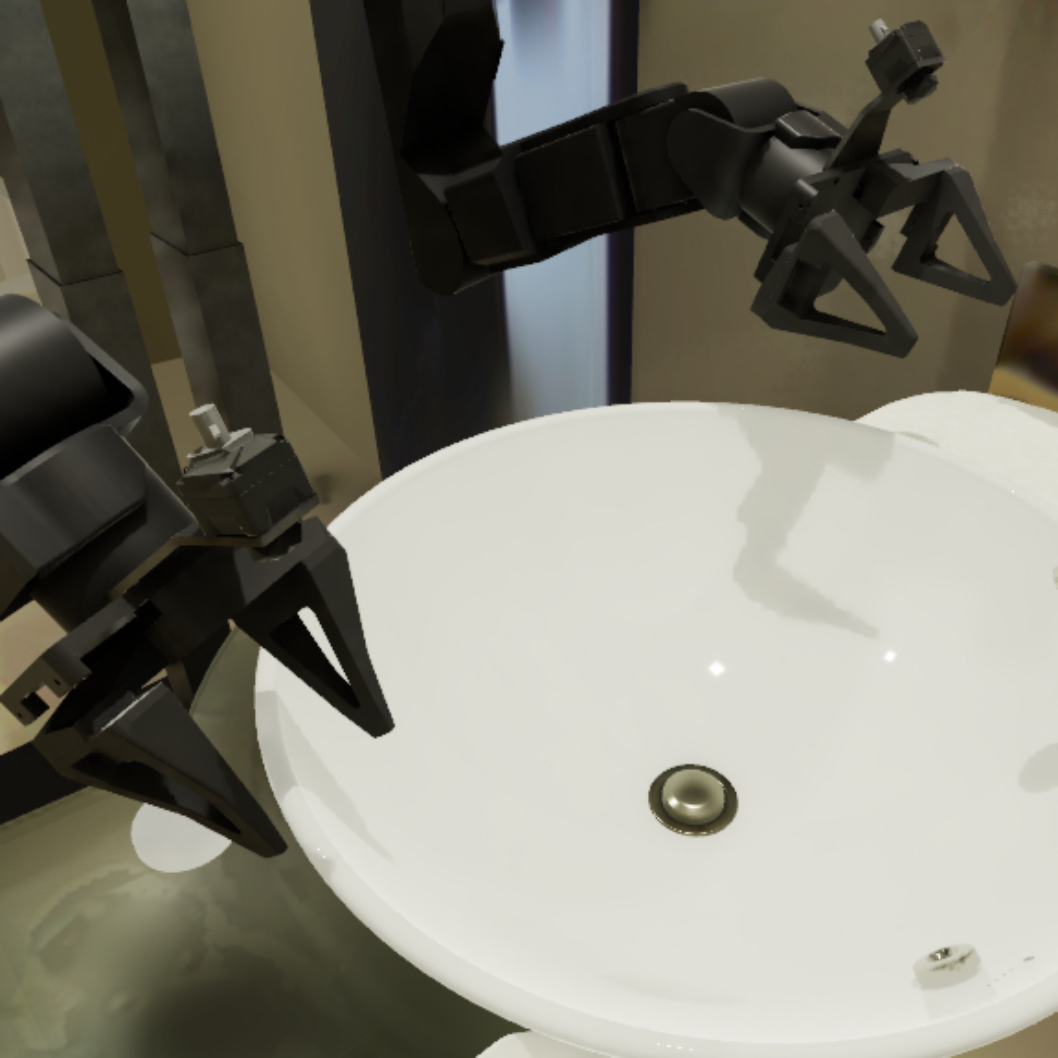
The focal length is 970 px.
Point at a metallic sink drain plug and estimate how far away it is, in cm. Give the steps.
Position in the image: (680, 792)
Opposite edges: (663, 797), (723, 797)
Size in pixels = 723 − 663 = 60 px
Real size ≈ 3.4 cm
Depth = focal length × real size / size in pixels = 970 × 3.4 / 60 = 55.0 cm
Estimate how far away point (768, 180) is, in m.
0.545
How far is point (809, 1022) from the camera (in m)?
0.373
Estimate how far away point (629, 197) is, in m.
0.647
